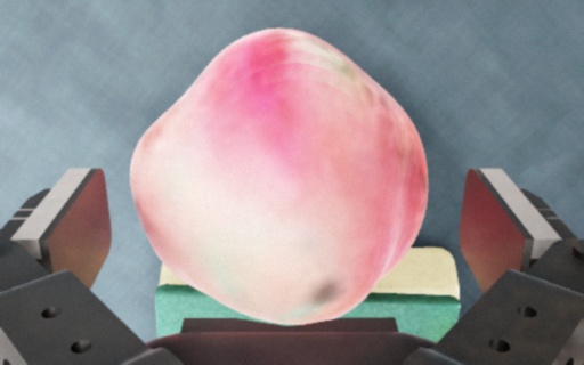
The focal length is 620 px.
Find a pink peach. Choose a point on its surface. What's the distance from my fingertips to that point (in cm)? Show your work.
Where the fingertips would meet: at (286, 194), depth ≈ 15.4 cm
Pink peach: at (300, 200), depth ≈ 12.3 cm
Forward = object depth - fingertip depth = 12.3 - 15.4 = -3.1 cm
Right of the fingertips ≈ 0.3 cm
Down from the fingertips ≈ 0.0 cm
Straight-line distance = √(forward² + right² + down²) = √((-3.1)² + 0.3² + 0.0²) = 3.1 cm
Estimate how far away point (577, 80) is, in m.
0.194
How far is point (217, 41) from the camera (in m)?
0.187
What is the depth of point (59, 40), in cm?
18.6
